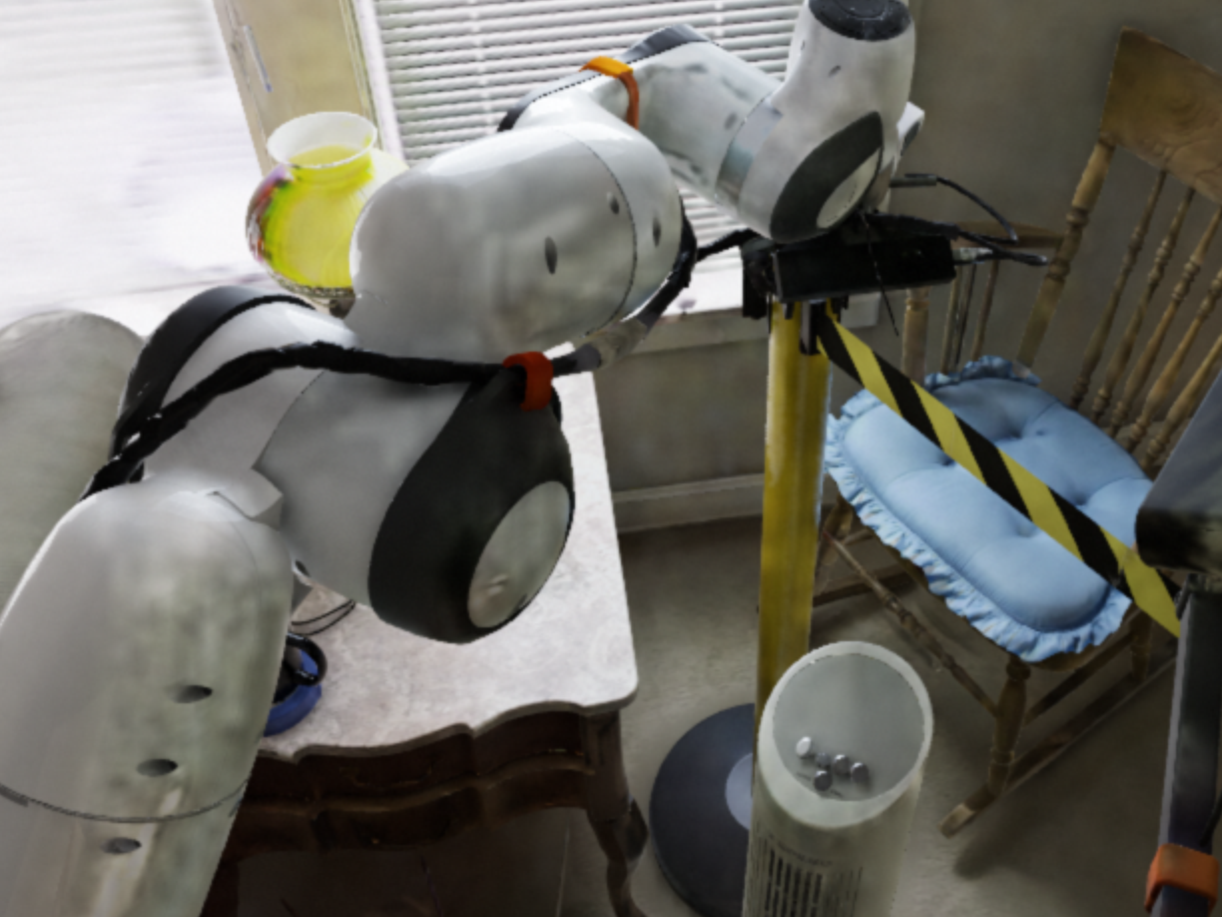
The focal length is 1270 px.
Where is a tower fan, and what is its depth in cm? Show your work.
Pixel: (843, 844)
Edges: (755, 782), (918, 797)
Size in the image = sqrt((918 - 755)^2 + (797 - 782)^2) = 164 px
Actual size ≈ 14.4 cm
Distance from the camera = focal length * actual size / size in the image = 1270 * 14.4 / 164 = 111.5 cm
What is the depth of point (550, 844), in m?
1.801
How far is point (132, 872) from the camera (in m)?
0.482
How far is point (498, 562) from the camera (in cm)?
51.6
